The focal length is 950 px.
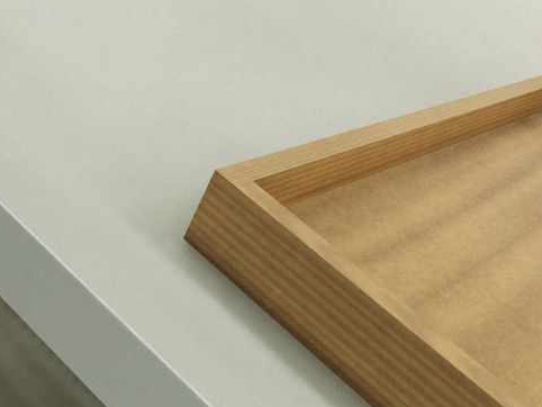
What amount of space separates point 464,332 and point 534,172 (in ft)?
0.483

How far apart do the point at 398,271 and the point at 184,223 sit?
67 millimetres

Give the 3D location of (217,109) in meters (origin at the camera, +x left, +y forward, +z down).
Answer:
(0.020, 0.355, -0.035)

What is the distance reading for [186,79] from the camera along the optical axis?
1.198 ft

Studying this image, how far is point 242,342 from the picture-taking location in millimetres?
249

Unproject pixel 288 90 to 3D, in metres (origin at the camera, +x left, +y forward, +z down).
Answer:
(-0.007, 0.397, -0.047)

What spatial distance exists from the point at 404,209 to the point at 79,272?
13.1 centimetres

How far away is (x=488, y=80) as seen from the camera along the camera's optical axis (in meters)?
0.520

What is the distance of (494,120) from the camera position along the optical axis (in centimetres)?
42.6

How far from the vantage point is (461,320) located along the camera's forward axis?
0.945ft

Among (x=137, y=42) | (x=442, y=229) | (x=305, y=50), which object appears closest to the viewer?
(x=442, y=229)

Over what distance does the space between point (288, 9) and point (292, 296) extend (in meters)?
0.258

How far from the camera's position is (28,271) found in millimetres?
251

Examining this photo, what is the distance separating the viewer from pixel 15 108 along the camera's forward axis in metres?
0.295

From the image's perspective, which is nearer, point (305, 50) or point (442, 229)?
point (442, 229)

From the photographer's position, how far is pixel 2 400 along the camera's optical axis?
4.288ft

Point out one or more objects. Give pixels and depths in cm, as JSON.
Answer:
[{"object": "wooden tray wall", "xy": [452, 118], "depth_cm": 37.7}]
